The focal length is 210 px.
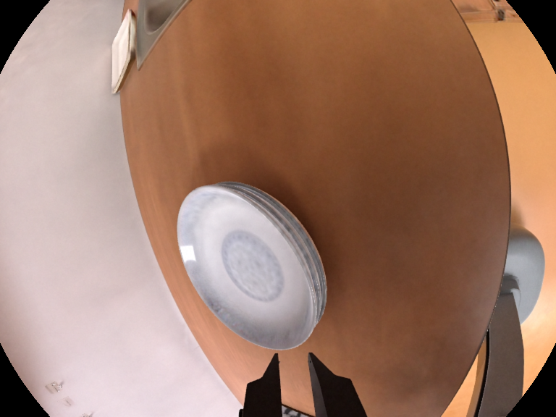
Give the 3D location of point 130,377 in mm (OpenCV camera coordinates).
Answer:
(-438, 503, 379)

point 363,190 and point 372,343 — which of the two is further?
point 372,343

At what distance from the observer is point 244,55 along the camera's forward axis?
19.8 cm

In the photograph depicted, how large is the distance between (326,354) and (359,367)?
0.179ft

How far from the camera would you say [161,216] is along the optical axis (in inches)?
16.89

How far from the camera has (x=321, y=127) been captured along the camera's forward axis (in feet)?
0.585

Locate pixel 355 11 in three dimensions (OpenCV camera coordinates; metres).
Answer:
(0.069, -0.174, 0.121)

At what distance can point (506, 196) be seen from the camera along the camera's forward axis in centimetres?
9.8

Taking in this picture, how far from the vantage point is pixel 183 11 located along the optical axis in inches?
9.06

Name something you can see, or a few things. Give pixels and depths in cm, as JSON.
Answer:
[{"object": "square white dish", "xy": [121, 37], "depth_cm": 38.1}, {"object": "white plate", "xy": [221, 247], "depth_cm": 26.1}, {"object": "steel sink", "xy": [148, 32], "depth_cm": 30.4}]

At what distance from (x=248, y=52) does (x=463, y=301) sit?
1.128 ft

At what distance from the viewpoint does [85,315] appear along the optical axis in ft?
1.114

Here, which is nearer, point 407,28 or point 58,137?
point 407,28

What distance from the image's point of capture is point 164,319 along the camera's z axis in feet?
1.718

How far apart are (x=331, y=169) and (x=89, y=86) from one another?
2.322 ft

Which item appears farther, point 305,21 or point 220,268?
point 220,268

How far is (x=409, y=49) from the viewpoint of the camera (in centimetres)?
11.2

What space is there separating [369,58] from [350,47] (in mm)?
20
